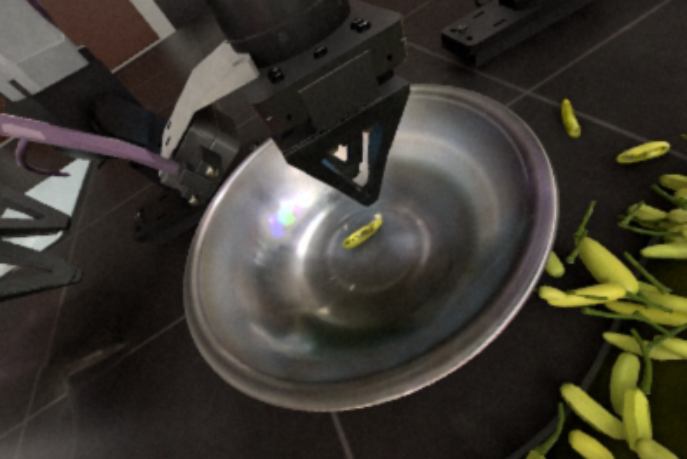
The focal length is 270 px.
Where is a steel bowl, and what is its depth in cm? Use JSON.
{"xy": [267, 290], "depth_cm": 24.7}
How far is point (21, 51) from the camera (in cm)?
19.0
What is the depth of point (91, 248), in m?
0.444
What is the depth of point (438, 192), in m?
0.254
